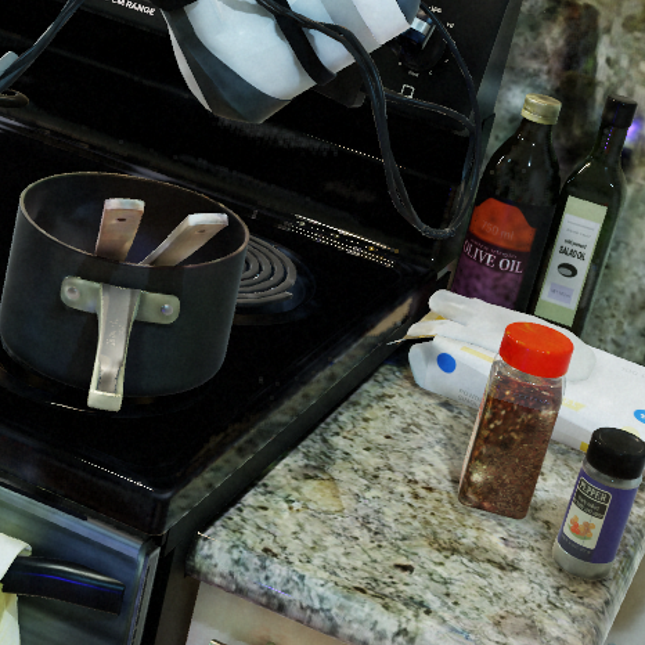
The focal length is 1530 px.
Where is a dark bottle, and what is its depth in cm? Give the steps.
Pixel: (522, 222)
Edges: (474, 202), (550, 222)
Apparent size = √((550 − 474)² + (222 − 202)²) = 79 px
Physical size ≈ 7.6 cm
Depth = focal length × physical size / apparent size = 1530 × 7.6 / 79 = 147.2 cm
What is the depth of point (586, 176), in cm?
146.9
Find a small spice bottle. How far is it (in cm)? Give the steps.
Pixel: (580, 543)
Edges: (566, 511), (624, 531)
Apparent size = √((624 − 566)² + (531 − 511)²) = 61 px
Physical size ≈ 4.5 cm
Depth = focal length × physical size / apparent size = 1530 × 4.5 / 61 = 112.9 cm
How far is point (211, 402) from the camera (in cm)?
116.5
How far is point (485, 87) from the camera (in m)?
1.482
